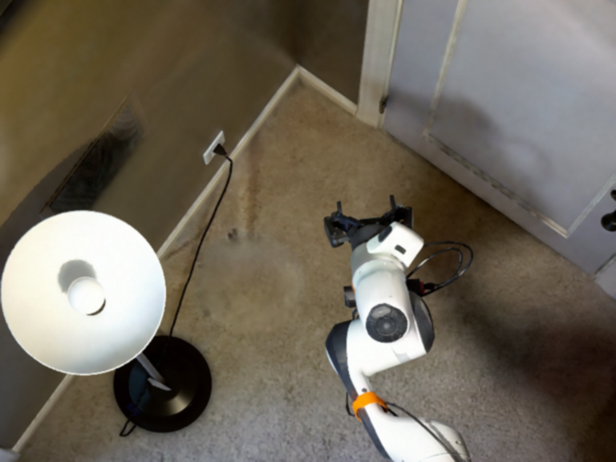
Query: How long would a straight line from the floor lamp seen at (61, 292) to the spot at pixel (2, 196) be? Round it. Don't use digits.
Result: Twenty-two centimetres
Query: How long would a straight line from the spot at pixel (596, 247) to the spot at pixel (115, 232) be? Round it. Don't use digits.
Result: One hundred sixty-six centimetres
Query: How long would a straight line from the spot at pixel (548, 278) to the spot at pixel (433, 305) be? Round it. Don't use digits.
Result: Twenty-seven centimetres
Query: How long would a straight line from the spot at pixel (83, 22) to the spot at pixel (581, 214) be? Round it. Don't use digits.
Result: One hundred eighty-one centimetres
